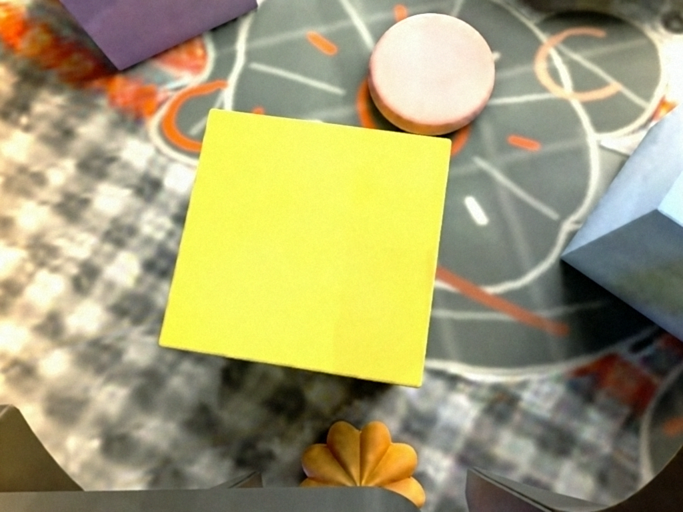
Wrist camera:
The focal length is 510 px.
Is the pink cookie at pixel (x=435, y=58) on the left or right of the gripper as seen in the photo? Right
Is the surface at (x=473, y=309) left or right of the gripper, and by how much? Right: 3.8cm
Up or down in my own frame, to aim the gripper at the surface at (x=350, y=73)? Up
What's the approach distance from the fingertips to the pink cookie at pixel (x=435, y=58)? 8.8cm
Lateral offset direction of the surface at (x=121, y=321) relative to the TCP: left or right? Left
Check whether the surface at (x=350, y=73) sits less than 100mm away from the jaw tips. No
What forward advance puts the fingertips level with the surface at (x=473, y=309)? 4.2cm
